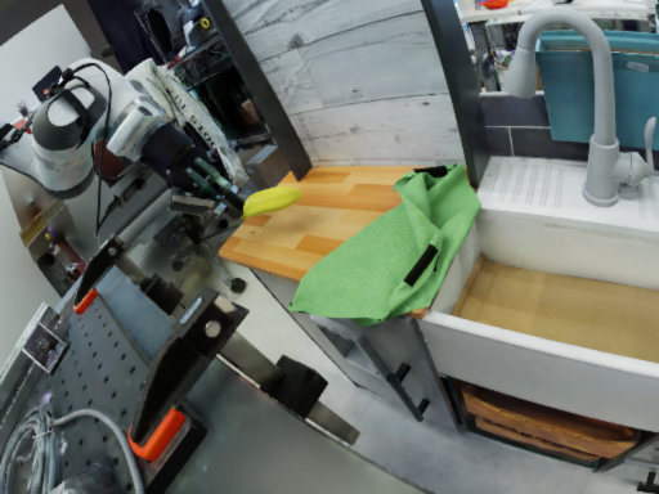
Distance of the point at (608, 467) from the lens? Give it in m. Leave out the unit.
0.399

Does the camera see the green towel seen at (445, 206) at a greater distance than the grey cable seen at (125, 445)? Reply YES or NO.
YES

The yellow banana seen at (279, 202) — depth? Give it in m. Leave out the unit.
0.460

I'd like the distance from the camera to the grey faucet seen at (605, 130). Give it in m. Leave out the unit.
0.248

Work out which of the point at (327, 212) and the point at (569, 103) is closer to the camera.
point at (569, 103)

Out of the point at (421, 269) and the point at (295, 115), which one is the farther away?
point at (295, 115)

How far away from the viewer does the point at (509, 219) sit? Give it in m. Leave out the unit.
0.374

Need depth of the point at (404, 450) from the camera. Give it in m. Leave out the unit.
0.716

